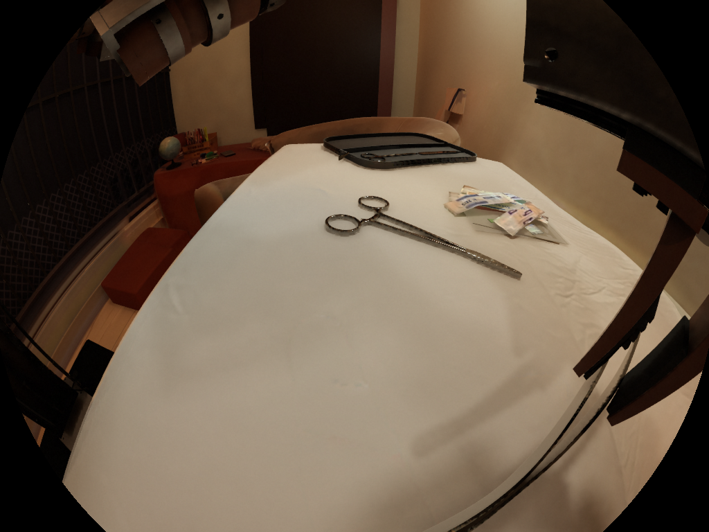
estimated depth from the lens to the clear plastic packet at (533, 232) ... 0.213 metres.
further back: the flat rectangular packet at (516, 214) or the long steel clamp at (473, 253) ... The flat rectangular packet.
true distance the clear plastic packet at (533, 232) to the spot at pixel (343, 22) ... 1.768 metres.
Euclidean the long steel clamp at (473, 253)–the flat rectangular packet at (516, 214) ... 0.104 metres.
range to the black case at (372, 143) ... 0.437 metres.
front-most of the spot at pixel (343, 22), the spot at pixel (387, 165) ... The spot at pixel (387, 165).
